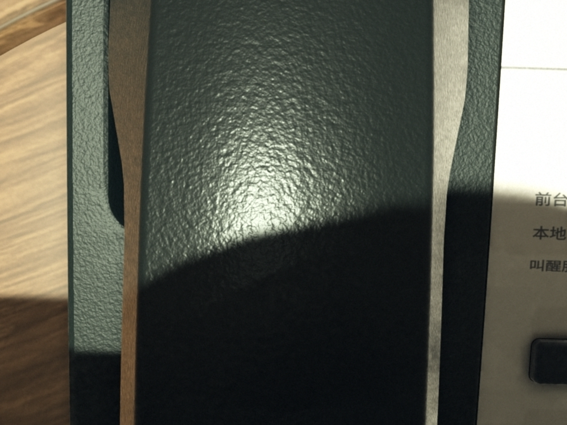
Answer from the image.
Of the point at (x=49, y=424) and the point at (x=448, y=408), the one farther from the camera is the point at (x=49, y=424).
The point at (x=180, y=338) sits 5.9 centimeters from the camera.
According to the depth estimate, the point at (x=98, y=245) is 10.4 centimeters from the camera.
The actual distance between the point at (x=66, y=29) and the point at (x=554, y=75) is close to 7.7 centimeters.
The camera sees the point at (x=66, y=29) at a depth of 10.0 centimeters.
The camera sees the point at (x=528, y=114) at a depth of 10.1 centimeters.
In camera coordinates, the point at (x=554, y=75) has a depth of 10.1 centimeters.
